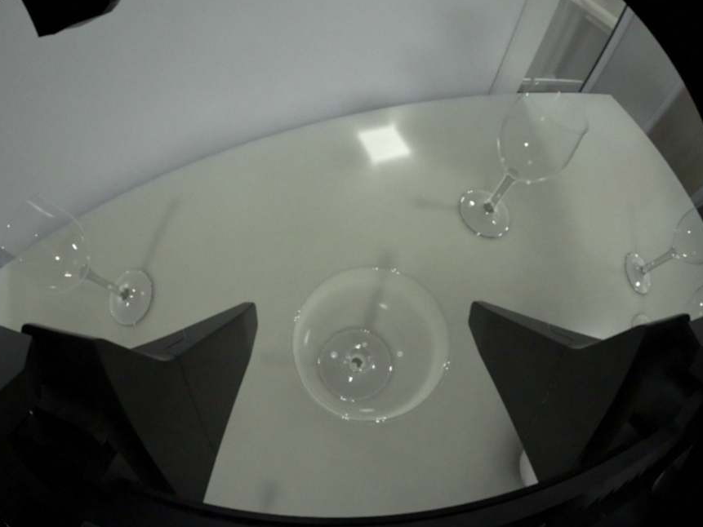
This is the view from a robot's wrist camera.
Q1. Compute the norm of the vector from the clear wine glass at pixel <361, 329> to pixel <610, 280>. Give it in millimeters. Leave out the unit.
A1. 297

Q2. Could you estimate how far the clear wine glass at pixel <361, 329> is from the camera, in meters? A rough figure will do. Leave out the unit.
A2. 0.16

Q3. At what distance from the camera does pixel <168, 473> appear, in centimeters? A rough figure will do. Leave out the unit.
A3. 5

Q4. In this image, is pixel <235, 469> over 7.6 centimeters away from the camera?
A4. Yes.

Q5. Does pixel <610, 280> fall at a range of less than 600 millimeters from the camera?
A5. Yes.

